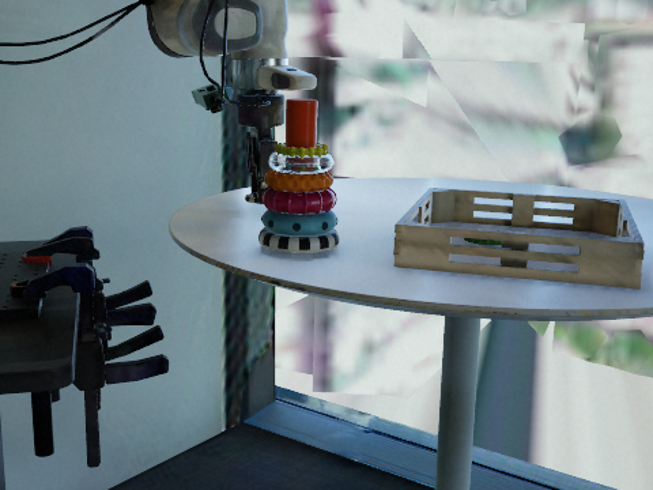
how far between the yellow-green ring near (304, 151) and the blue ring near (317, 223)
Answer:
0.09 metres.
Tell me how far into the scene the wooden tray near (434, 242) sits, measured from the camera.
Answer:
1.03 metres.
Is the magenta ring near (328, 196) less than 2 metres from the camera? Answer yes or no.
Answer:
Yes.
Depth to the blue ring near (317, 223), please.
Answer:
1.09 metres.
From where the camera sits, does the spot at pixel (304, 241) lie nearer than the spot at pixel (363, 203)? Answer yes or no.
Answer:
Yes.
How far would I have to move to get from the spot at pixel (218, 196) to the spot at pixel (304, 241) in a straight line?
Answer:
0.46 metres.
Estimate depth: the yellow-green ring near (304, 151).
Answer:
1.08 metres.
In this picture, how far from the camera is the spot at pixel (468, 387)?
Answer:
1.38 metres.
